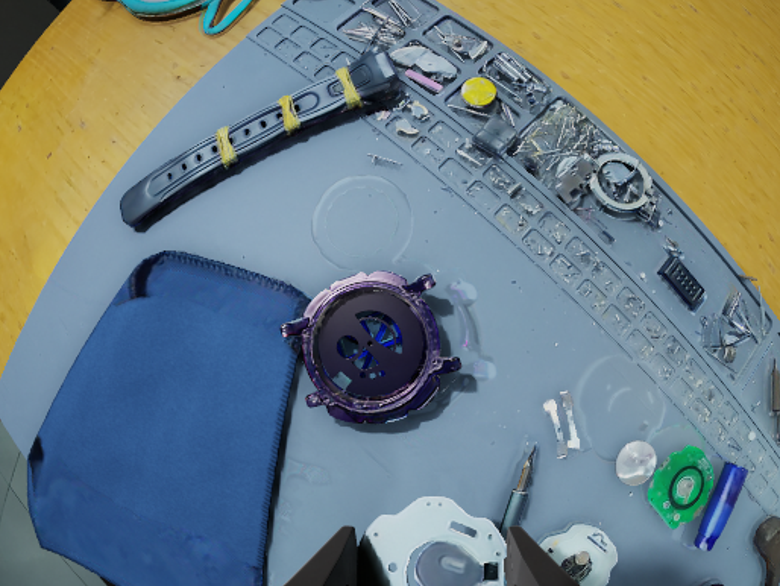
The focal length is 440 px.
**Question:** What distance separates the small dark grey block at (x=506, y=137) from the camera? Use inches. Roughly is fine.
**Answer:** Roughly 6 inches.

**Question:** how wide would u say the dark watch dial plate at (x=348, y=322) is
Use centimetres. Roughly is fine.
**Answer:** I'd put it at 4 centimetres.

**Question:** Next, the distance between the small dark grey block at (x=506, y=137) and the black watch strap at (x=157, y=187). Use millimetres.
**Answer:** Approximately 149 millimetres.

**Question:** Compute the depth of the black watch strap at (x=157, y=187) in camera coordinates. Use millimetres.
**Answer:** It's 153 millimetres away.

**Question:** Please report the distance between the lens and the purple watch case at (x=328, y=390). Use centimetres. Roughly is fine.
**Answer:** 15 centimetres from the camera.

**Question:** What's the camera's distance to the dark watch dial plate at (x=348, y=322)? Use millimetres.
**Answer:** Roughly 155 millimetres.

